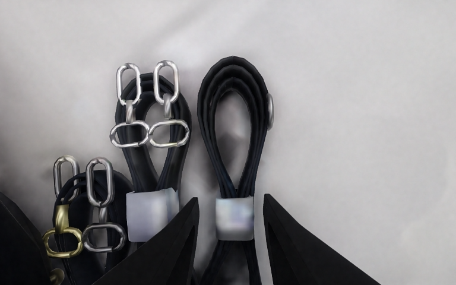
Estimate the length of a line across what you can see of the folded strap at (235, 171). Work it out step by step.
True span: about 10.6 cm
Edge pixels: (235, 55), (235, 240)
Span in the image = 240 - 55 = 185 px
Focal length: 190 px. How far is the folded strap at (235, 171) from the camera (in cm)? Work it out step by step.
Distance from the camera = focal length * true span / span in the image = 190 * 10.6 / 185 = 10.9 cm
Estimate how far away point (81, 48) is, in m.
0.137
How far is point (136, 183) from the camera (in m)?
0.111
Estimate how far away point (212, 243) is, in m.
0.134
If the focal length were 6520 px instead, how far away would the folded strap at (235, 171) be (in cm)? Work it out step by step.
Distance from the camera = focal length * true span / span in the image = 6520 * 10.6 / 185 = 373.6 cm
